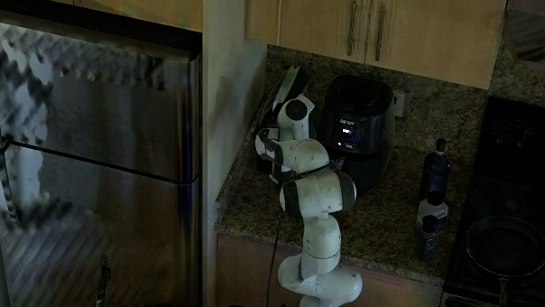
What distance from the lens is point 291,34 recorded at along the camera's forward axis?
393.9cm

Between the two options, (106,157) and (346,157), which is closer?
(106,157)

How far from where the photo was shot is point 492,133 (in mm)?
4225

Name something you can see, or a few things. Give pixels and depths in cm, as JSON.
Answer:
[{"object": "pepper container", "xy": [429, 237], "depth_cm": 401.7}, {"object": "frying pan", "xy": [501, 253], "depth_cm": 404.9}, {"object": "fridge door", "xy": [137, 78], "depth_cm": 362.3}]

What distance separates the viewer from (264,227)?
4.19 m

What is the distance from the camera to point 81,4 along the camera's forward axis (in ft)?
11.87

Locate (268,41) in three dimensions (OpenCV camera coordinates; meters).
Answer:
(-0.013, -0.372, 3.984)

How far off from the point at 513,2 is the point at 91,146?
1.40m

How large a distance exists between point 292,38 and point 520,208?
1.03m

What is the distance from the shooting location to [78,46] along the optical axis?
361.1 cm

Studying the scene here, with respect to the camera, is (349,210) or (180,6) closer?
(180,6)

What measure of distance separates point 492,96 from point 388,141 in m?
0.40

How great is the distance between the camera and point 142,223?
4.05 metres

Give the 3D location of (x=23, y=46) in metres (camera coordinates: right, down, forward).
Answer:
(-0.760, -0.327, 3.674)

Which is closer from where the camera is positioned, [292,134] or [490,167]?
[292,134]

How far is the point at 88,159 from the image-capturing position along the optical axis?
3.94 meters

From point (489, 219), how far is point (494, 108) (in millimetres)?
389

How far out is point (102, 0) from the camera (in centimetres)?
358.3
